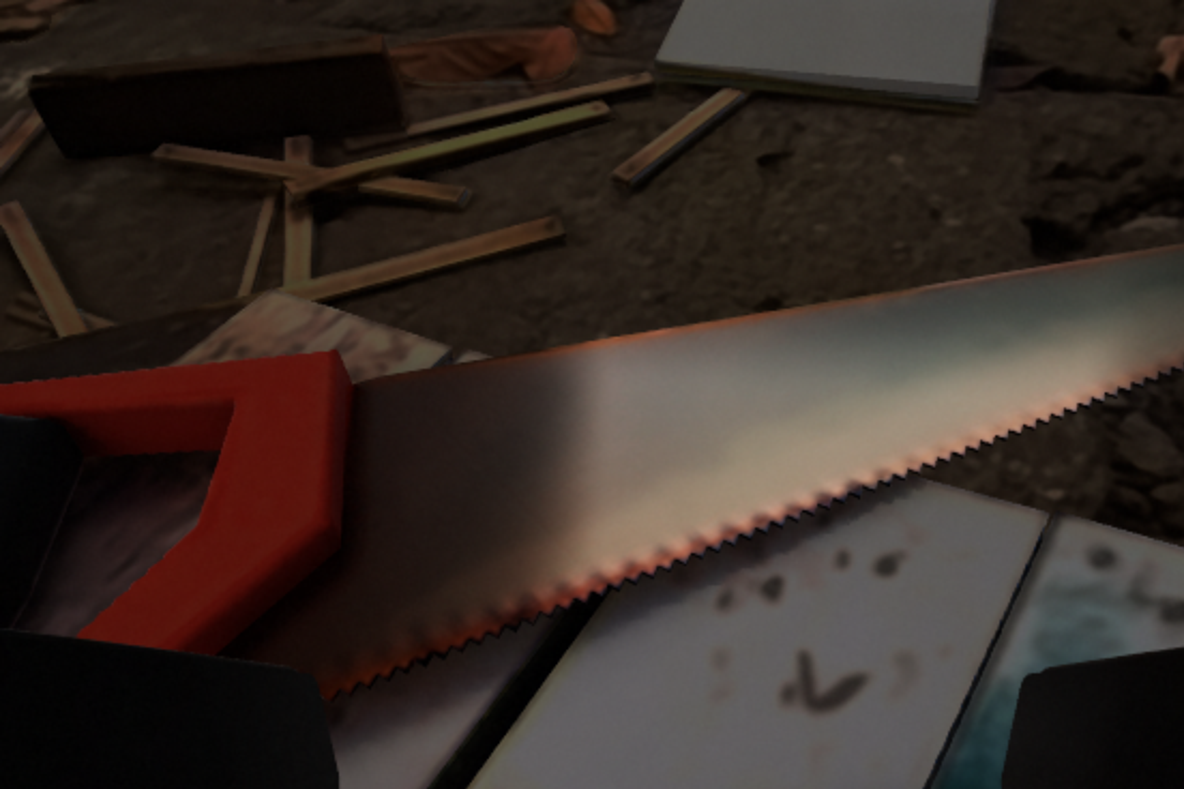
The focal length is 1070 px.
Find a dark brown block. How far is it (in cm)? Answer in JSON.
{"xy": [89, 129], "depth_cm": 91.7}
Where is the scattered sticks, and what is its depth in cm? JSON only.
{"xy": [625, 86], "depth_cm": 93.6}
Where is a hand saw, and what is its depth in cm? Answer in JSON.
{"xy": [590, 468], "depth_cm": 26.0}
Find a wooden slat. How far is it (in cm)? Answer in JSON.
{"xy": [258, 166], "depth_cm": 87.9}
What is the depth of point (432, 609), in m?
0.23
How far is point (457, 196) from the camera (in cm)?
84.8
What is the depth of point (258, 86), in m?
0.89
